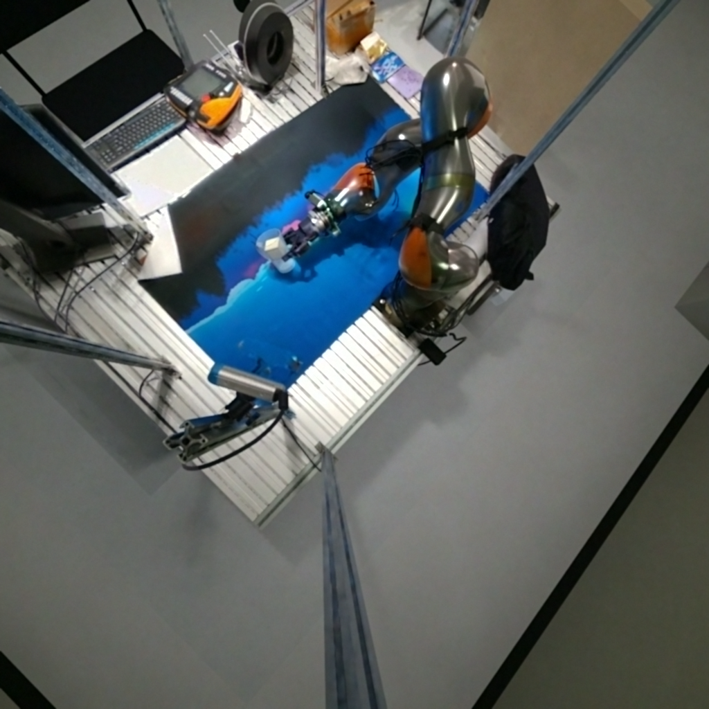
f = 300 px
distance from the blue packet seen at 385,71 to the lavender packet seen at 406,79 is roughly 100 mm
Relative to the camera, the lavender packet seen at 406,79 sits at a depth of 1317 mm.
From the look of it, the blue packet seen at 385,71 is 1313 mm from the camera.
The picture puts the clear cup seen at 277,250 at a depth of 1001 mm.
